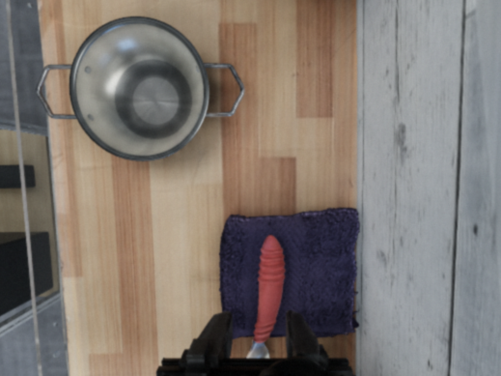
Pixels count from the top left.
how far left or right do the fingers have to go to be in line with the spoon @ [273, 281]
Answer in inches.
0.5 in to the right
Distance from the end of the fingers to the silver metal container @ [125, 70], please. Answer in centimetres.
21.4 cm
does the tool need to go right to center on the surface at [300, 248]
Yes
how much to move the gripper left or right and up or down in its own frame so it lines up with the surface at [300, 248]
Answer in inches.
1.3 in to the right; 1.6 in up
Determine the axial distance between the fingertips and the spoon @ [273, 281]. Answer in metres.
0.020 m
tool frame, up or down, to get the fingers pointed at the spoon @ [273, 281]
Up
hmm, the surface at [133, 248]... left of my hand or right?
Left
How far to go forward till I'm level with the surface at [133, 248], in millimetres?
49 mm
